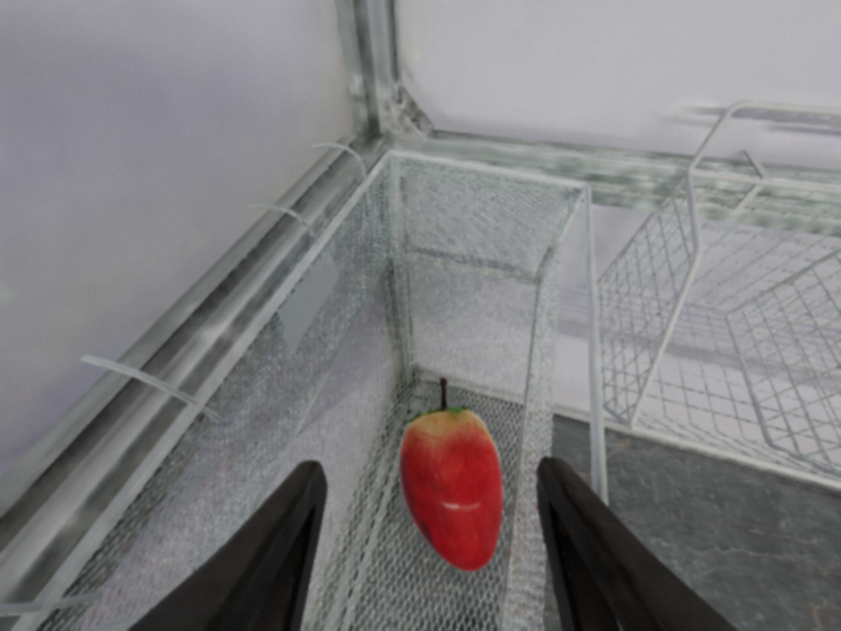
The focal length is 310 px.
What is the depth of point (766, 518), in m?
0.405
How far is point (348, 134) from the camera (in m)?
0.225
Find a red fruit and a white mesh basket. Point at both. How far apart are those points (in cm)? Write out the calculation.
Red fruit: pixel (447, 515), depth ≈ 14.6 cm
White mesh basket: pixel (293, 317), depth ≈ 15.2 cm
Offset across the image ≈ 11.9 cm
Depth offset = 15.2 - 14.6 = 0.6 cm
Total distance = √(offset across the image² + depth offset²) = √(11.9² + 0.6²) = 11.9 cm
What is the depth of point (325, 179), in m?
0.201
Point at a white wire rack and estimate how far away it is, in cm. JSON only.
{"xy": [686, 178], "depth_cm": 18.4}
